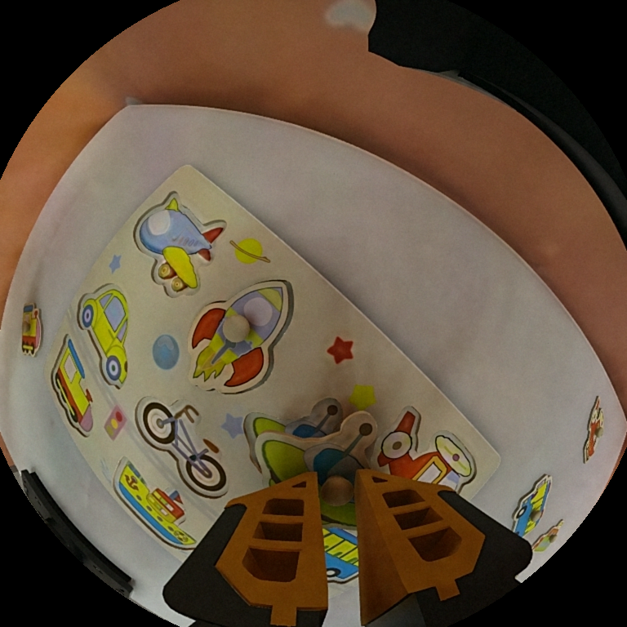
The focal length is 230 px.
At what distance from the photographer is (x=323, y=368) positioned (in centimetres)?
10.7

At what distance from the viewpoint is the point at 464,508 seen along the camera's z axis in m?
0.035

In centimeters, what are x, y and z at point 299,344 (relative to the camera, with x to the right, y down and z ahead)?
(-0.7, 1.5, 10.8)

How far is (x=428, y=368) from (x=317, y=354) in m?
0.060

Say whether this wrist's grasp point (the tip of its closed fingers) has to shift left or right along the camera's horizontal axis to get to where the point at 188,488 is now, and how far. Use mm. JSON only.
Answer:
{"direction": "left", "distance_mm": 81}

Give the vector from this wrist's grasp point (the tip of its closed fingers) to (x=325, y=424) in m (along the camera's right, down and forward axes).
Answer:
(-0.003, -0.009, 0.031)

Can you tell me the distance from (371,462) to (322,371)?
5.7 cm

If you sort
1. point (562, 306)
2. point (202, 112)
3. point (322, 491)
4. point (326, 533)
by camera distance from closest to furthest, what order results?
point (322, 491)
point (326, 533)
point (562, 306)
point (202, 112)

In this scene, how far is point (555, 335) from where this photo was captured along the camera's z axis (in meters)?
0.115

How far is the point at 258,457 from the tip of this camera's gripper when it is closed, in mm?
31

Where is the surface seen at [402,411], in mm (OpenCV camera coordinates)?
(45, 49, 106)

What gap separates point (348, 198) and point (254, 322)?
0.089 m

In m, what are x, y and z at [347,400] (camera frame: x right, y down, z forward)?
(0.016, 0.041, 0.104)

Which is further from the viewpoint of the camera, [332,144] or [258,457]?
[332,144]

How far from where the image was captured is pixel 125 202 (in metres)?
0.129

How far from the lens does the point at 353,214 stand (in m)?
0.125

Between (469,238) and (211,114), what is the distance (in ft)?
0.760

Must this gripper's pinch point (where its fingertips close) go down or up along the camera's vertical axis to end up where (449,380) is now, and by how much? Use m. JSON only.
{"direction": "up", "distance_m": 0.026}

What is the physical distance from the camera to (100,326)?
0.111 metres

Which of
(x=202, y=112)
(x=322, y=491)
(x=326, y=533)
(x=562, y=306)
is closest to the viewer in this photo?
(x=322, y=491)

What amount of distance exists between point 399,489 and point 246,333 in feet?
0.278

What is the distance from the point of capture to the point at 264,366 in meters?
0.106

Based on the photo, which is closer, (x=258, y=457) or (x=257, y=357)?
(x=258, y=457)

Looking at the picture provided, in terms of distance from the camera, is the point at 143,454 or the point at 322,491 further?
the point at 143,454

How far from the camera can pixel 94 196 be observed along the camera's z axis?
132 mm

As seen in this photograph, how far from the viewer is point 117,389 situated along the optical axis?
4.06 inches

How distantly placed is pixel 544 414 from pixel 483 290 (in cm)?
11.8
